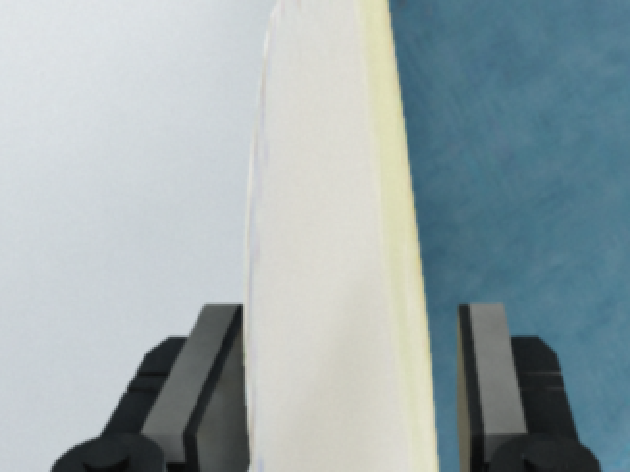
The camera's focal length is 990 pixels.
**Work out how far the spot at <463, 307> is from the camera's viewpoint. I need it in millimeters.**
around 143 mm

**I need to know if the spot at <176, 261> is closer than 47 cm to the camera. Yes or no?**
yes

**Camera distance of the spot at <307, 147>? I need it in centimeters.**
around 15.3 cm

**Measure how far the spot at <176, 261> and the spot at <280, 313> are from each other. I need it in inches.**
around 4.9 in

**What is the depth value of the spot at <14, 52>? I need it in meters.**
around 0.236 m

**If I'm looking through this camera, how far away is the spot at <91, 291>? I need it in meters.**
around 0.261 m

